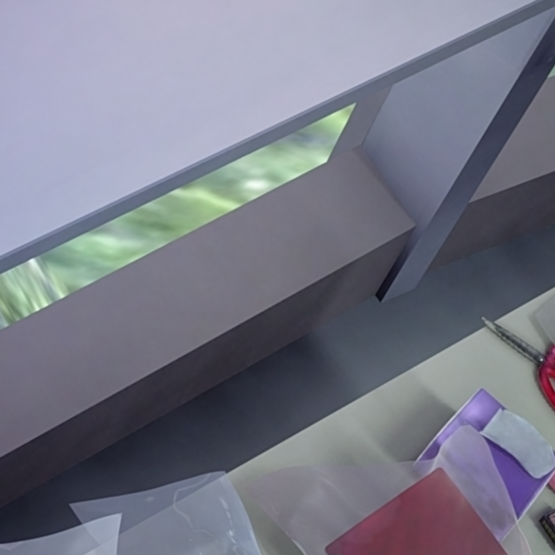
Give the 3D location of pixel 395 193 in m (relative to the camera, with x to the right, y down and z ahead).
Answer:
(0.180, -0.128, 2.958)

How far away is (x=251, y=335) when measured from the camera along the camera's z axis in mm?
2835

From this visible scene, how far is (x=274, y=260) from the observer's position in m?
2.830

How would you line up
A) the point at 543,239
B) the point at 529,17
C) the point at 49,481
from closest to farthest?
1. the point at 529,17
2. the point at 49,481
3. the point at 543,239

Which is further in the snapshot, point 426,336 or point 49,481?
point 426,336

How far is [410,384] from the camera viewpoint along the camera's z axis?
2090mm

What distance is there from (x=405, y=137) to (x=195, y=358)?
46.7 cm

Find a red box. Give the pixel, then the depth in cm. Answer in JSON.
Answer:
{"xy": [372, 553], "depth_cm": 188.3}

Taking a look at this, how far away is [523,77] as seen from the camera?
2631mm

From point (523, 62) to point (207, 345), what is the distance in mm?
593

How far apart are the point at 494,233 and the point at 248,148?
3.729ft

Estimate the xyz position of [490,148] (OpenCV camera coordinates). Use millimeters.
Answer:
(307, -186, 2790)

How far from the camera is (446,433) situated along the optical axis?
1989 millimetres

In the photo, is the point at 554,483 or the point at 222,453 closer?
the point at 554,483

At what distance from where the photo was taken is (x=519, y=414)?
2.112 meters

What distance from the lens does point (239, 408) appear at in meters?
2.916

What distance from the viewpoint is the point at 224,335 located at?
9.034 ft

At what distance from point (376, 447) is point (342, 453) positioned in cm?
4.0
